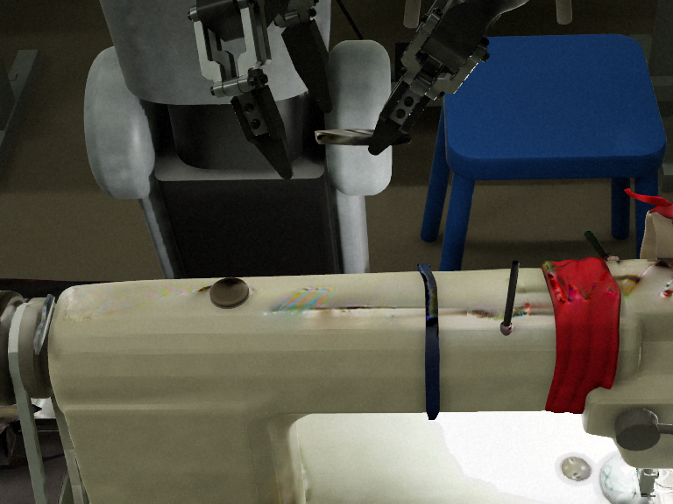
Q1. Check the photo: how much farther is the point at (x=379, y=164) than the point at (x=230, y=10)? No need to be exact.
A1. 40 cm.

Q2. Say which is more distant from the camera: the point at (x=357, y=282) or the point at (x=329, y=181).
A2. The point at (x=329, y=181).

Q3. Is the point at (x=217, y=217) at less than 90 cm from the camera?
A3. No.

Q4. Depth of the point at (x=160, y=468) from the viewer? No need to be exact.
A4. 82 cm.

